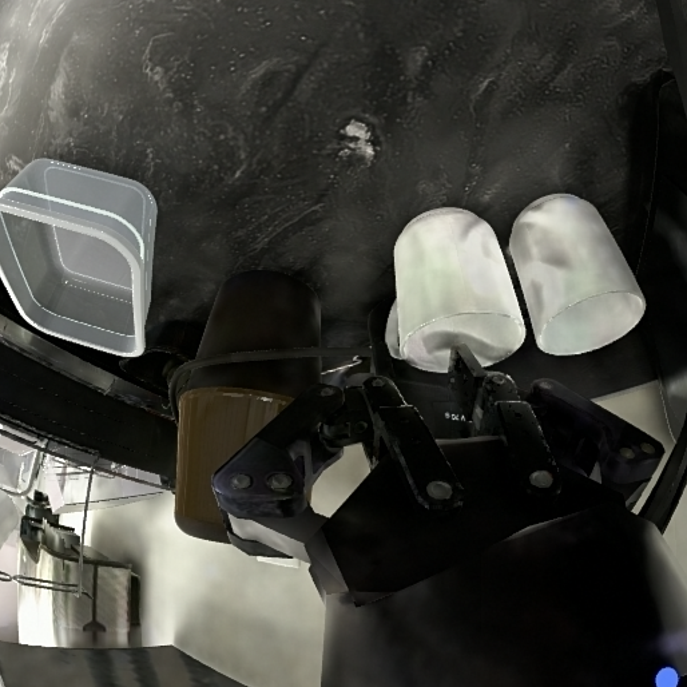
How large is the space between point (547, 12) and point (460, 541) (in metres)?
0.216

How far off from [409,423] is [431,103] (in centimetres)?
16.4

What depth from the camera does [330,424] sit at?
0.392 feet

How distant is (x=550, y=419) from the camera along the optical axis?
0.124 m

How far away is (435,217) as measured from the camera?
21.1 centimetres

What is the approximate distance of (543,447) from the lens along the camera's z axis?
3.21 inches

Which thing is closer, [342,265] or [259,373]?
[259,373]

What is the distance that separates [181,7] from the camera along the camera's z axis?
3.99 inches

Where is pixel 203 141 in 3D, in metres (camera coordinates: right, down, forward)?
(-0.084, -0.120, 0.176)

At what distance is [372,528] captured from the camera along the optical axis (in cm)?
7.0

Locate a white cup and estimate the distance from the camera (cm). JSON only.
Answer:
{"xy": [473, 280], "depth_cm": 18.1}

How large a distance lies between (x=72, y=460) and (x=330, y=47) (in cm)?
46.4

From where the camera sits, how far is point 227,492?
0.251ft

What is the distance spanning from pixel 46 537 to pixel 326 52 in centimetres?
89.2

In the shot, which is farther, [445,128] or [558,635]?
[445,128]

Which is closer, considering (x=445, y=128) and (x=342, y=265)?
(x=445, y=128)

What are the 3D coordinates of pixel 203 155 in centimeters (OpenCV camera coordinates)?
(-8.7, -11.5, 18.5)

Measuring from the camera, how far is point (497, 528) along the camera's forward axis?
0.067 meters

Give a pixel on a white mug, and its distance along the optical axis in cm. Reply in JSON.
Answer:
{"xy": [559, 257], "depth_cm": 17.6}
